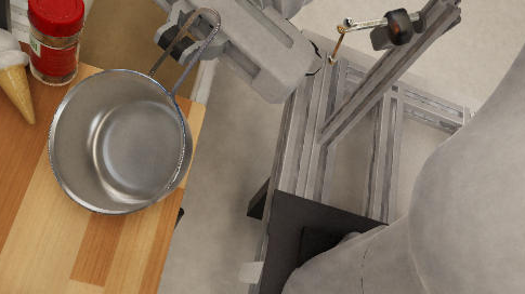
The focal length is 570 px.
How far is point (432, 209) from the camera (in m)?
0.235
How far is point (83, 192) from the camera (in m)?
0.517
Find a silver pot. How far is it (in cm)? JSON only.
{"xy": [125, 138], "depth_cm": 54.7}
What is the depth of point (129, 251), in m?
0.535
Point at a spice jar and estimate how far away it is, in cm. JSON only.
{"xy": [46, 62], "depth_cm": 53.0}
